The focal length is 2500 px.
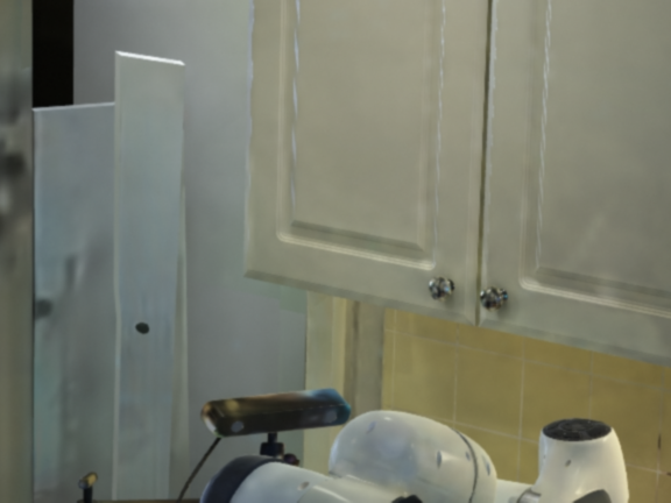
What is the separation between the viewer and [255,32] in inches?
124.73

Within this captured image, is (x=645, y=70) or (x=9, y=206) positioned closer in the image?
(x=645, y=70)

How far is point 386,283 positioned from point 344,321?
45.6 cm

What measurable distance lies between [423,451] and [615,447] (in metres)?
0.383

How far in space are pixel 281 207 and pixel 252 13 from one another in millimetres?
249

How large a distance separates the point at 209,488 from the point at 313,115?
1.046 metres

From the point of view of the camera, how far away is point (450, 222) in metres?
3.010

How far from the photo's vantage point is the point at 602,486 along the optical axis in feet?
8.100

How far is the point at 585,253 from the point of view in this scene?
2889 millimetres

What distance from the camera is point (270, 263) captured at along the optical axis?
320.7cm

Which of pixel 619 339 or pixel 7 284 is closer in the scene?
pixel 619 339

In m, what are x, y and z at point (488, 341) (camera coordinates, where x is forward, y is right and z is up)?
(3.384, 0.207, -0.122)

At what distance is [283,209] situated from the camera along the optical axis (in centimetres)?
318.5

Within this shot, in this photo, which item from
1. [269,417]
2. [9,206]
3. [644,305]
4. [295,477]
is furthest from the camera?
[9,206]

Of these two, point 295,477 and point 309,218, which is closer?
point 295,477

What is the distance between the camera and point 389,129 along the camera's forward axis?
10.007ft

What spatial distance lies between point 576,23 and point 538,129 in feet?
0.451

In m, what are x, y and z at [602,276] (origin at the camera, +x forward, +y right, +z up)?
(2.877, 0.308, -0.029)

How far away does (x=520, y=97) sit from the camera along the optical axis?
291.7 cm

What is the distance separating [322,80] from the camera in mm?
3109

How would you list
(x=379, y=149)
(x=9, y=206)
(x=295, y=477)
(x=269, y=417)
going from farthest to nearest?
(x=9, y=206), (x=379, y=149), (x=269, y=417), (x=295, y=477)

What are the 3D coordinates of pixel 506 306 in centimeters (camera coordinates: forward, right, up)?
(297.4, 20.3, -6.6)

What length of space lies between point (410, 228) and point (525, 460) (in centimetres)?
47.5
